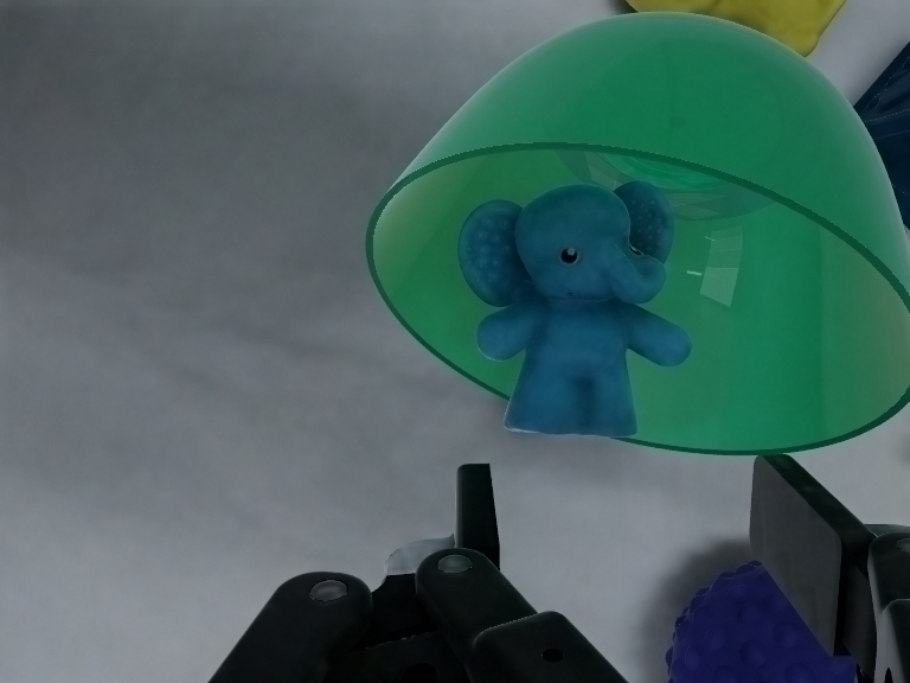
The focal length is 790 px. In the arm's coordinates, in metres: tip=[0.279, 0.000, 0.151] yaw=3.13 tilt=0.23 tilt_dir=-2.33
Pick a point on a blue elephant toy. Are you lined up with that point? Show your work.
Blue elephant toy: at (598, 242)
Going straight down, the gripper lands at: (511, 409)
Error right in the picture ≈ 0.028 m
Error up in the picture ≈ 0.054 m
Picture right, in the arm's axes = (cos(yaw), sin(yaw)) = (cos(3.13), sin(3.13)) = (-1.000, 0.012)
Picture up, in the arm's axes = (-sin(yaw), cos(yaw)) = (-0.012, -1.000)
Move = error right × picture right + error up × picture up = 0.028 × (-1.000, 0.012) + 0.054 × (-0.012, -1.000) = (-0.029, -0.054) m
Goal = tip + move = (0.279, 0.000) + (-0.029, -0.054) = (0.250, -0.054) m
Length of the move = √((-0.029)² + (-0.054)²) = 0.061 m
Lined up (within 0.02 m)? 0.061 ≥ 0.02, so no
